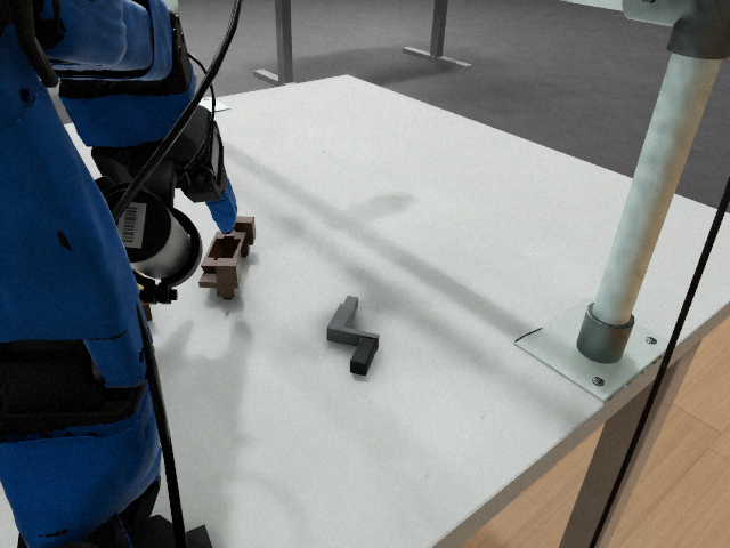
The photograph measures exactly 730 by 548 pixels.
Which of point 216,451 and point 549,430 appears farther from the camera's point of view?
point 549,430

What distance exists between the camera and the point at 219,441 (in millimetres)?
343

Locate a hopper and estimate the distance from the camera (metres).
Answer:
(234, 243), 0.493 metres

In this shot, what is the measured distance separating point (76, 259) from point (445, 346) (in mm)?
300

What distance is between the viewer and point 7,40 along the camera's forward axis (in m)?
0.131

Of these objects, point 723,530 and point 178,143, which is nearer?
point 178,143

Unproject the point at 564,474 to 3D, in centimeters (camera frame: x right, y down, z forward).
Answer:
(42.1, 42.3, 123.2)

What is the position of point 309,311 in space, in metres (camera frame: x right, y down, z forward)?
(-0.043, 0.029, 0.452)

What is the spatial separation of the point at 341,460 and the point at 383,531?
0.162 ft

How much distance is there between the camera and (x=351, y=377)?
0.392 m

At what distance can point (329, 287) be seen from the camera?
480 millimetres

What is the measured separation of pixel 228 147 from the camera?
2.390ft

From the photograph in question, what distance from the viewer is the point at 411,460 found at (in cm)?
33.6

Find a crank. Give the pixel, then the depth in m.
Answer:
(341, 319), 0.425 m

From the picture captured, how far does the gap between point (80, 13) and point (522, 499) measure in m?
1.214

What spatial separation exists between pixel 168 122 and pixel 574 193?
48.2cm

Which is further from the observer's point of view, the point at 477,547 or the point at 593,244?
the point at 477,547

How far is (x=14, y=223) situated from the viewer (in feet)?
0.494

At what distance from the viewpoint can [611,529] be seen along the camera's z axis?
813 millimetres
